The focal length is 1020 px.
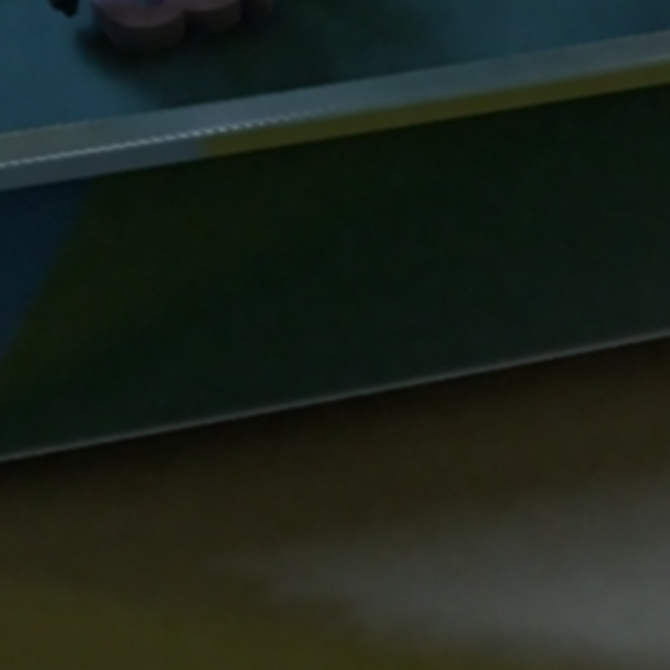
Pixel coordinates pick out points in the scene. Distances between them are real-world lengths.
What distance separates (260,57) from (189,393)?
0.333ft

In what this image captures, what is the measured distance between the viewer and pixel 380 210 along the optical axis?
0.357 feet

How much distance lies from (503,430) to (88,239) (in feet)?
0.24

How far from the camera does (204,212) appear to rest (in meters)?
0.10

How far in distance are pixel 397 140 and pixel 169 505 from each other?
0.06m

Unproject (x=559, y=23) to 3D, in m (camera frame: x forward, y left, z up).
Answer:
(0.220, -0.048, 0.066)

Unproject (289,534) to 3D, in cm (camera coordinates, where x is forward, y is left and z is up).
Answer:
(13.7, 0.6, -2.5)

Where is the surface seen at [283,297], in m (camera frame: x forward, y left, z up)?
(0.117, 0.006, 0.004)

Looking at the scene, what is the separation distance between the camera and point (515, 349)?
0.469 ft

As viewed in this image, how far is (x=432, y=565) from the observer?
0.14 m

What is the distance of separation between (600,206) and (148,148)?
2.24 inches

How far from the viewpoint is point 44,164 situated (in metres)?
0.08

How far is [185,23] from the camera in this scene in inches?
8.26

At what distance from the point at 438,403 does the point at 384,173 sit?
0.06 m

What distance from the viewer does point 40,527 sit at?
0.13 metres

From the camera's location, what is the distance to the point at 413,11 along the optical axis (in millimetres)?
222

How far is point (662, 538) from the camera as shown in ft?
0.46

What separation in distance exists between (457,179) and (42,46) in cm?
13.2
